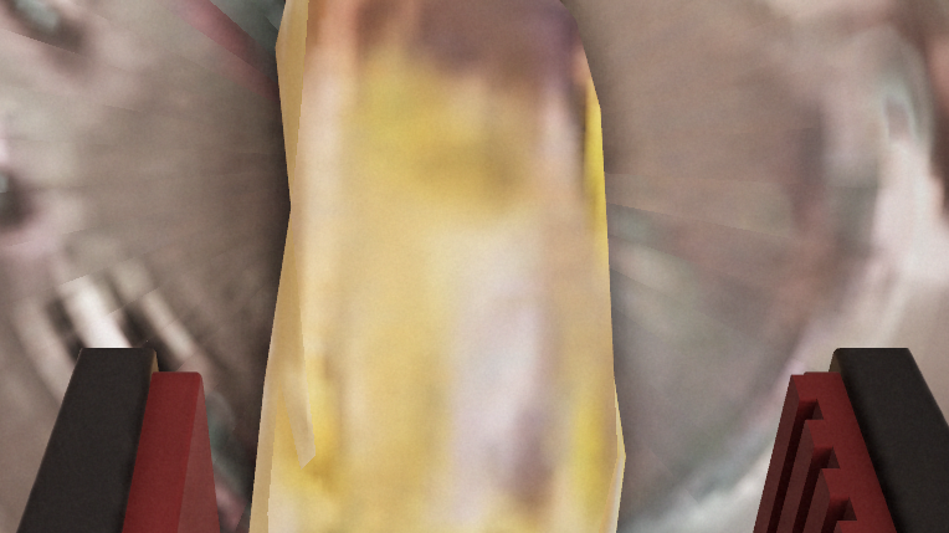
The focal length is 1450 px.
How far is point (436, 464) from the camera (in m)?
0.14
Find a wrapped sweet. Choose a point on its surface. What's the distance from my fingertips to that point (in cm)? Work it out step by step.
Where the fingertips would meet: at (489, 498), depth ≈ 9.6 cm
Wrapped sweet: at (376, 384), depth ≈ 13.5 cm
Ahead = object depth - fingertip depth = 13.5 - 9.6 = 3.9 cm
Right of the fingertips ≈ -0.8 cm
Down from the fingertips ≈ -0.7 cm
Distance = sqrt(ahead^2 + right^2 + down^2) = sqrt(3.9^2 + (-0.8)^2 + (-0.7)^2) = 4.0 cm
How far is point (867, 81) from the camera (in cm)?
14.8
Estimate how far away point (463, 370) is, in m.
0.14
